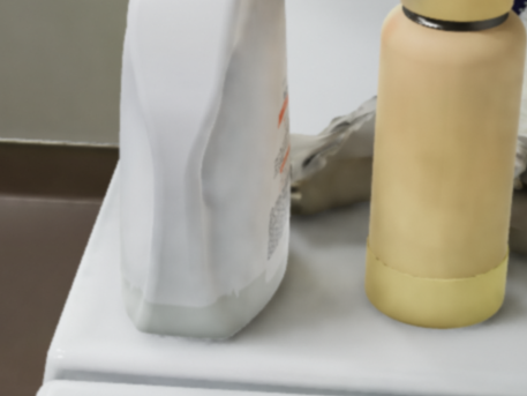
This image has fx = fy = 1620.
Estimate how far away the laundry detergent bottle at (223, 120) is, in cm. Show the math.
True span ~ 11.1 cm
Edge pixels: (119, 120), (289, 120)
Span in the image = 289 - 119 = 170 px
Depth = focal length * true span / span in the image = 1620 * 11.1 / 170 = 105.8 cm
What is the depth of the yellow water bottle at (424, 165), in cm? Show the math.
True span ~ 8.9 cm
Edge pixels: (373, 162), (514, 171)
Span in the image = sqrt((514 - 373)**2 + (171 - 162)**2) = 141 px
Depth = focal length * true span / span in the image = 1620 * 8.9 / 141 = 102.3 cm
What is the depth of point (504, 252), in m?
1.07
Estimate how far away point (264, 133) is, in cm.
103.0
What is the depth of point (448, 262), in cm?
104.2
